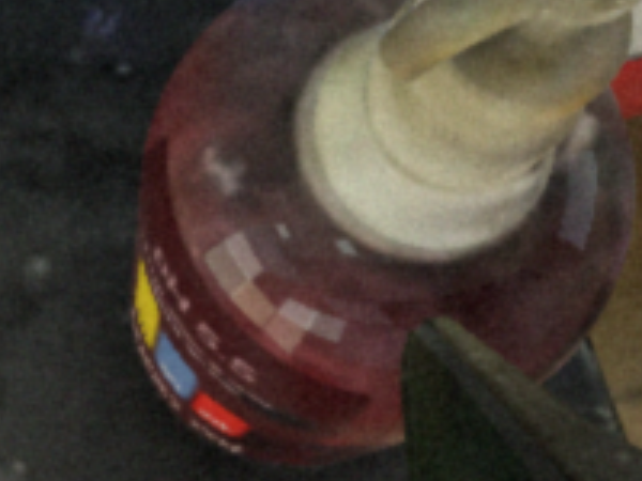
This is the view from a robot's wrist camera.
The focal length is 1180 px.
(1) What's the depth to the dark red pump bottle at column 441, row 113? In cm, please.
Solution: 17.6 centimetres
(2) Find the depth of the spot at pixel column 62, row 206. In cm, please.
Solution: 36.2 centimetres
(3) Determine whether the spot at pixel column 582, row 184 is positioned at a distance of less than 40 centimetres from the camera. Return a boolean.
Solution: true
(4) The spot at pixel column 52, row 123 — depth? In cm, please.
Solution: 36.8 centimetres
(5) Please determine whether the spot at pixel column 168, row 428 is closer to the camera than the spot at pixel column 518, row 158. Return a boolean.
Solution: false
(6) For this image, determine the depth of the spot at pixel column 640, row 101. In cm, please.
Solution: 152.7 centimetres
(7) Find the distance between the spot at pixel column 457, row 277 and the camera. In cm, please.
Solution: 21.0 centimetres
